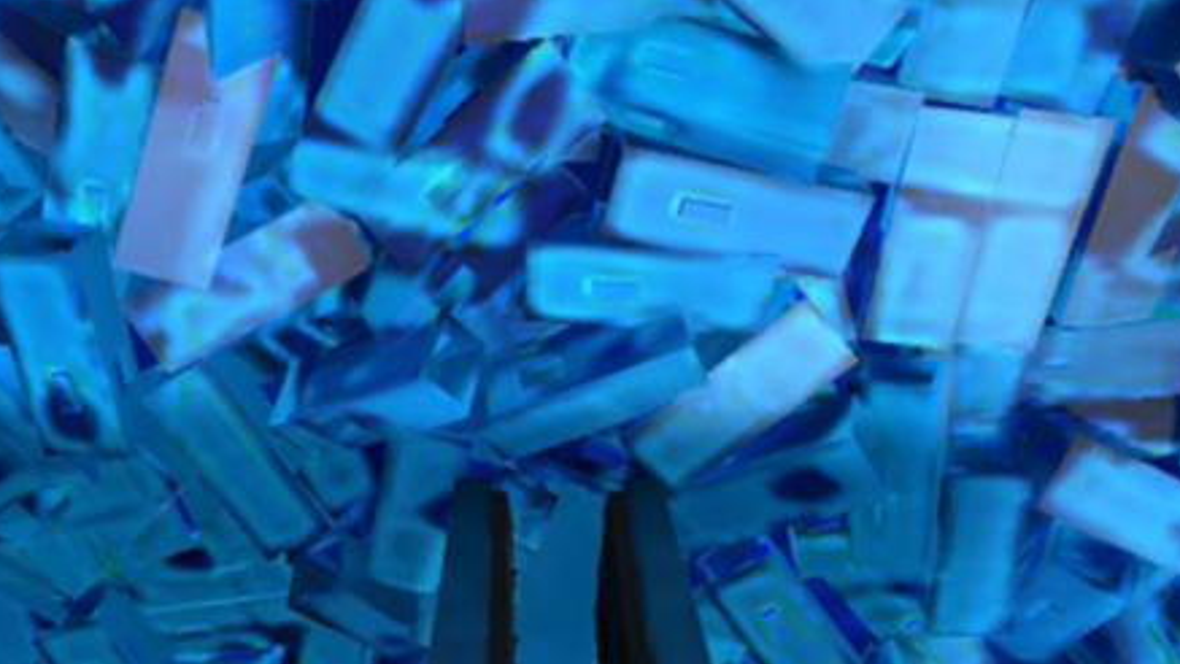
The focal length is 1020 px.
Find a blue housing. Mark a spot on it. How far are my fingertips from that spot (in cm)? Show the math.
Where the fingertips would meet: at (555, 561), depth: about 12.3 cm
Blue housing: at (614, 365), depth: about 11.0 cm
Forward = object depth - fingertip depth = 11.0 - 12.3 = -1.3 cm
Right of the fingertips: about 0.6 cm
Down from the fingertips: about -2.3 cm
Total distance = sqrt(forward^2 + right^2 + down^2) = sqrt((-1.3)^2 + 0.6^2 + (-2.3)^2) = 2.7 cm
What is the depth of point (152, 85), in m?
0.10
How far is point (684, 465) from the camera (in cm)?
11.7
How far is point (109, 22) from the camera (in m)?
0.10
